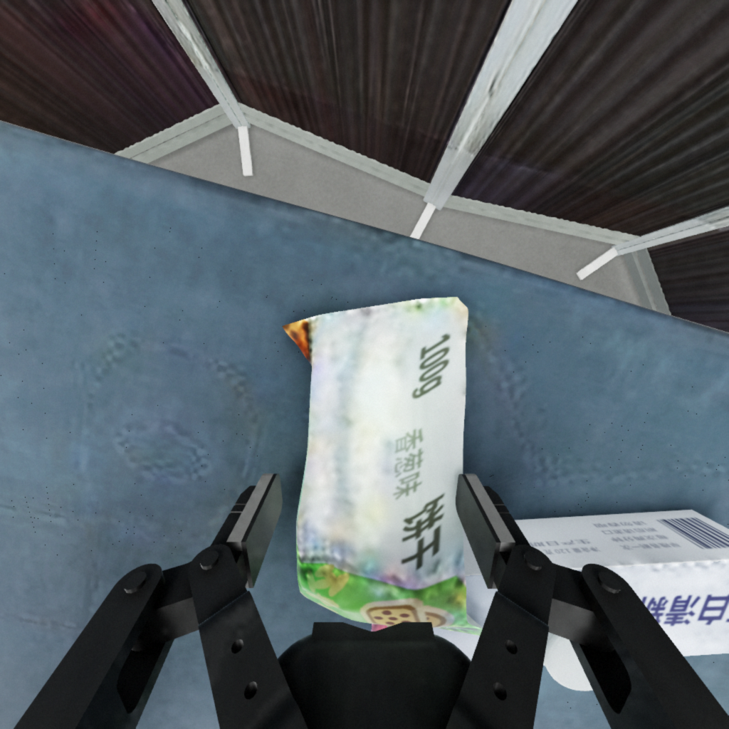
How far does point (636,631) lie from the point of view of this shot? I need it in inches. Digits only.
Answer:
3
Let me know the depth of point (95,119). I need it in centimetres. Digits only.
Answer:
64
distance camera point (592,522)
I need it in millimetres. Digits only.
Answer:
174
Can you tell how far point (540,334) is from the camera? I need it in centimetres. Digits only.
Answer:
16
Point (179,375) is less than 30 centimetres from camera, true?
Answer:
Yes.
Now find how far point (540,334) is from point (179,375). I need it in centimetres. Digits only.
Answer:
22
